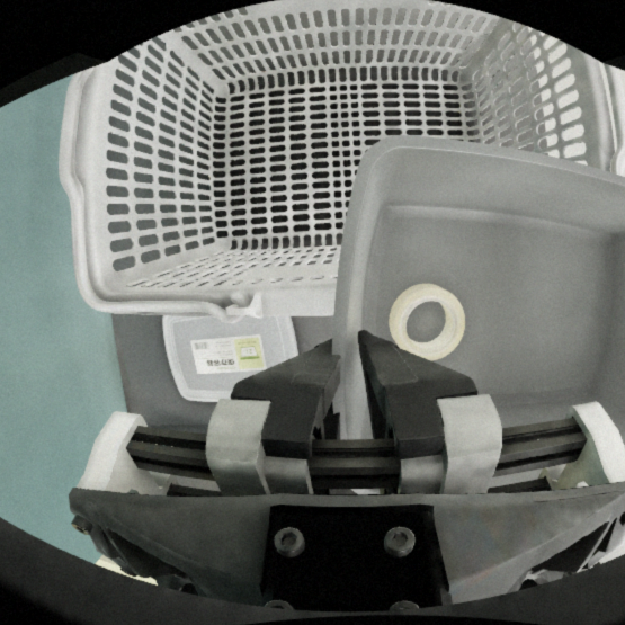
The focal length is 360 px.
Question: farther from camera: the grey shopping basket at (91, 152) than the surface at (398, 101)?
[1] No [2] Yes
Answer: 1

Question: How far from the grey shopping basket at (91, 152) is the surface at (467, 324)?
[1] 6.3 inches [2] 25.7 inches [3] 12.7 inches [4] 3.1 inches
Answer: 3

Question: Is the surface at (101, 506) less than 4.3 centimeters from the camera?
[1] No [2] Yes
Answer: 1

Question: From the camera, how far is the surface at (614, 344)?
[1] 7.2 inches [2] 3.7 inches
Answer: 1

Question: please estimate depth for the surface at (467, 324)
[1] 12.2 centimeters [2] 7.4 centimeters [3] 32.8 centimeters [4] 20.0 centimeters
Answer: 4

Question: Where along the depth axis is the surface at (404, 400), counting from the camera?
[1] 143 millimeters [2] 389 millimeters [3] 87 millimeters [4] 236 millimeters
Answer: 3

